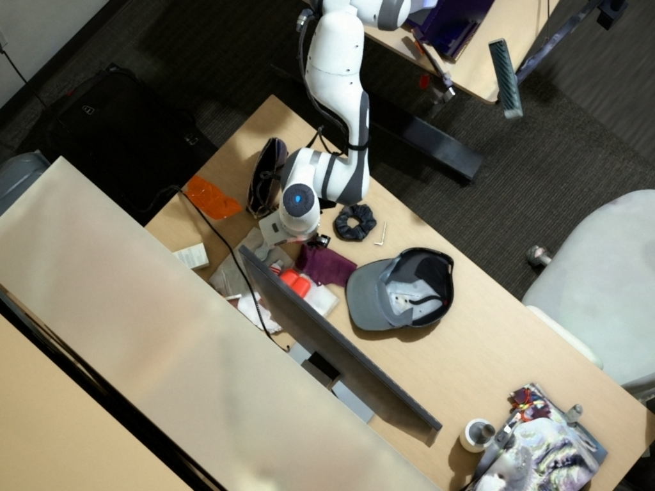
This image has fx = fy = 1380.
the white cylinder at (478, 428) observed depth (meters) = 3.06
true distance the grey cap at (419, 300) to the dark scrunchie at (370, 224) (meters) = 0.21
depth reading for the black cable at (174, 187) (meters) = 3.32
sensor-to-orange bag at (201, 200) distance (meters) = 3.24
the black computer monitor at (366, 387) observed depth (meters) = 2.75
deeper of the surface at (75, 162) and the dark scrunchie at (370, 224) = surface at (75, 162)
the grey cap at (419, 300) observed depth (meters) = 3.25
camera depth of the surface at (175, 307) (meters) = 2.47
